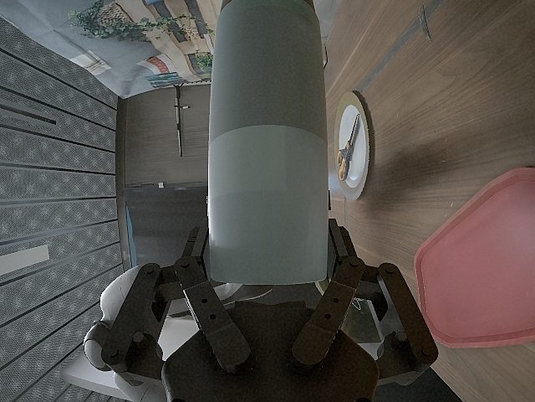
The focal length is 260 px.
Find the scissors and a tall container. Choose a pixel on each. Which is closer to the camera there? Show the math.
Scissors: pixel (344, 154), depth ~ 62.2 cm
Tall container: pixel (282, 203), depth ~ 12.6 cm
Comparison: 12.6 < 62.2
Answer: tall container
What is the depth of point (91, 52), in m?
0.587
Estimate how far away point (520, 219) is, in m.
0.149
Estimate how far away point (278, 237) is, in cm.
12.3
